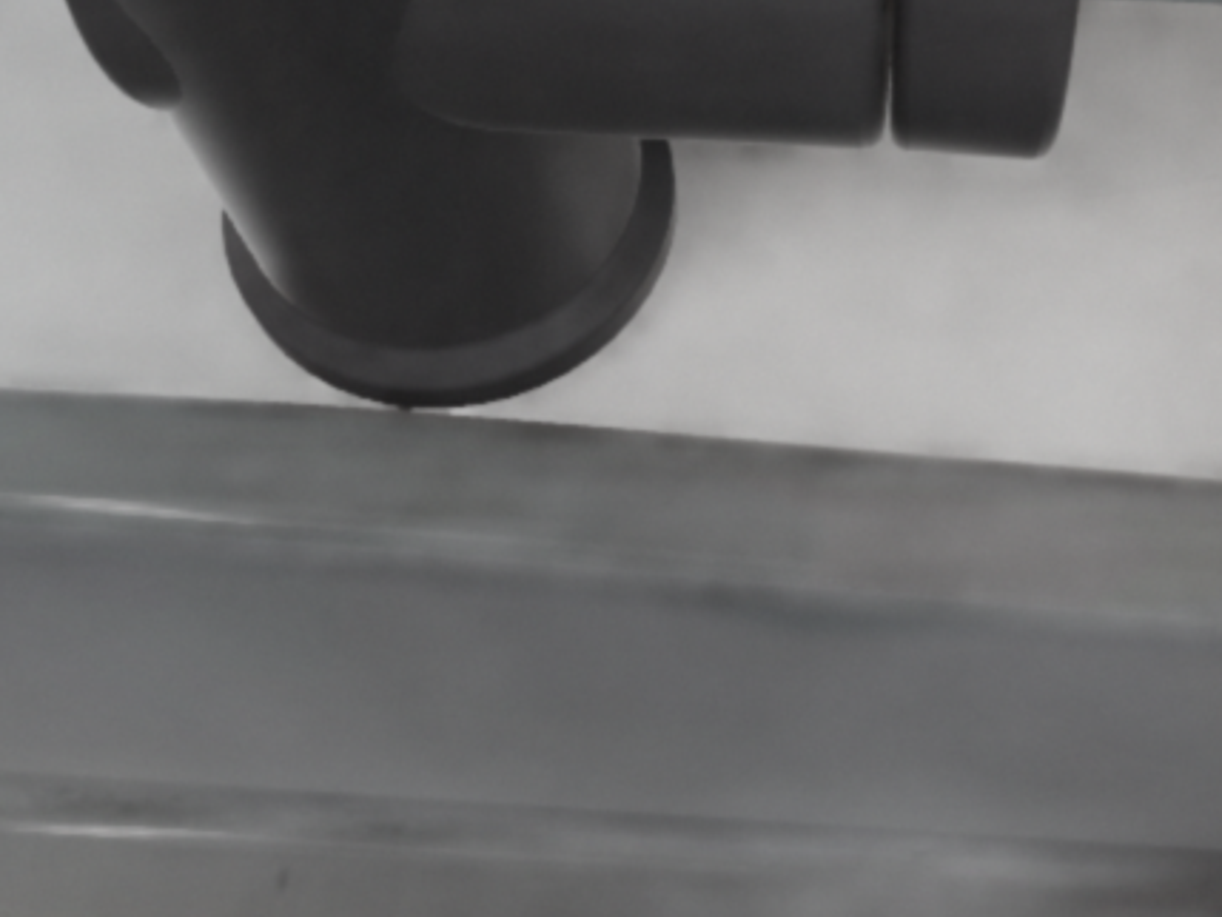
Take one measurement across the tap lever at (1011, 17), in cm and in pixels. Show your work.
Actual span ≈ 1.0 cm
Edges: (894, 12), (1076, 21)
Span in pixels = sqrt((1076 - 894)^2 + (21 - 12)^2) = 182 px
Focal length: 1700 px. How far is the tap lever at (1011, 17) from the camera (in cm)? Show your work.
Distance = focal length * actual span / span in pixels = 1700 * 1.0 / 182 = 9.3 cm
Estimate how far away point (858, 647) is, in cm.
13.1
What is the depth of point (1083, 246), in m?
0.142
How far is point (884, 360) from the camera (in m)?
0.137
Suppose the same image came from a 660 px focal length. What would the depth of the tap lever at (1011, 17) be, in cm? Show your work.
Distance = focal length * actual span / span in pixels = 660 * 1.0 / 182 = 3.6 cm
